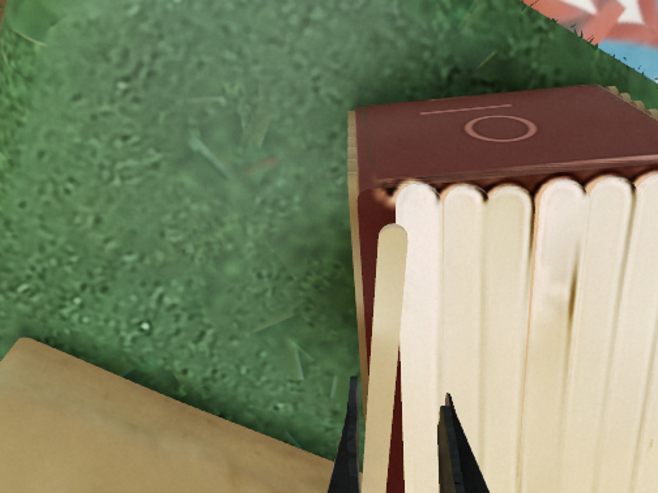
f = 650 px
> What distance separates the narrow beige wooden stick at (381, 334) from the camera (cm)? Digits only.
13.8
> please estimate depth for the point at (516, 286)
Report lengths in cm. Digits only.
13.4
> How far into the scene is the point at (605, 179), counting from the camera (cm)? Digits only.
12.6
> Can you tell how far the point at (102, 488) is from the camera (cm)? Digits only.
19.4
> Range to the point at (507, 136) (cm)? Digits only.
15.1
